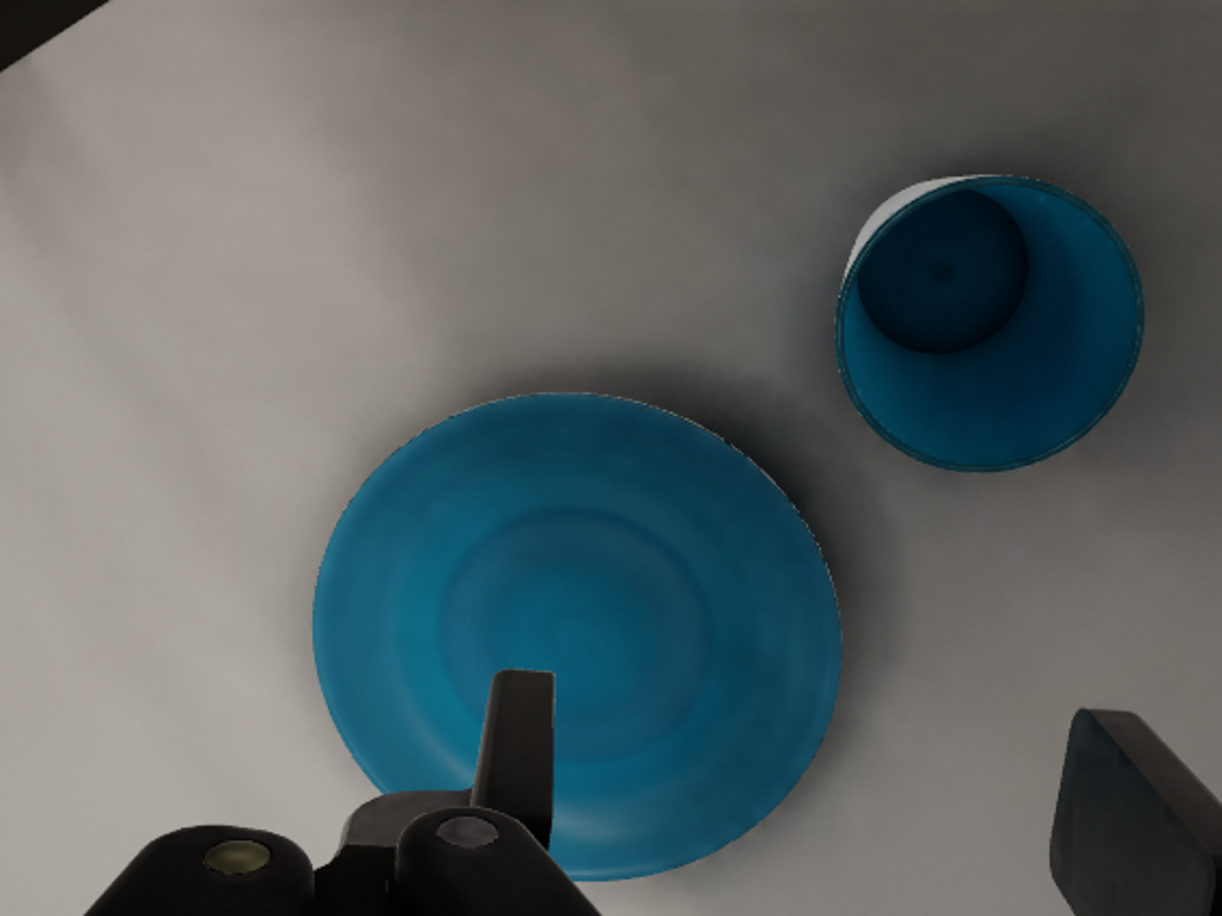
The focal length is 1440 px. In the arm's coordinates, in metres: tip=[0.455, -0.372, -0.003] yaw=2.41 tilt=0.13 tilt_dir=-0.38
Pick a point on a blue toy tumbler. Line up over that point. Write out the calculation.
Blue toy tumbler: pixel (968, 337)
Going straight down, the gripper lands at: (782, 511)
Offset right in the image: about 0.029 m
Offset up in the image: about 0.032 m
Image right, in the arm's axes = (cos(yaw), sin(yaw)) = (cos(2.41), sin(2.41)) = (-0.744, 0.668)
Image up, in the arm's axes = (-sin(yaw), cos(yaw)) = (-0.668, -0.744)
Move = offset right * image right + offset up * image up = 0.029 * (-0.744, 0.668) + 0.032 * (-0.668, -0.744) = (-0.043, -0.004) m
New position = tip + move = (0.455, -0.372) + (-0.043, -0.004) = (0.412, -0.376) m
Length of the move = sqrt((-0.043)^2 + (-0.004)^2) = 0.043 m
Lined up already (within 0.02 m)? 0.043 >= 0.02, so no
